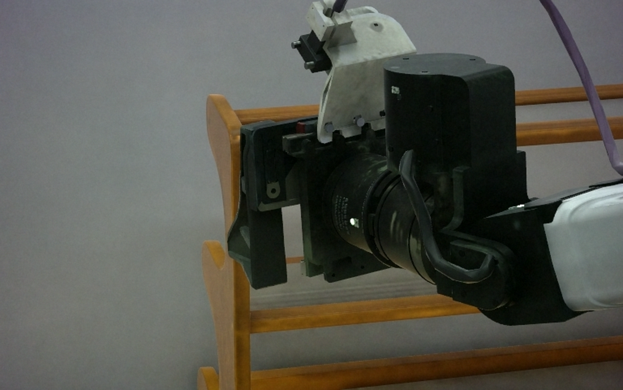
Seen from the camera, the point at (160, 56) lies at a depth of 1.28 m.
The point at (36, 266) is at a depth of 1.31 m.
The point at (417, 292) sits 1.23 m from the camera.
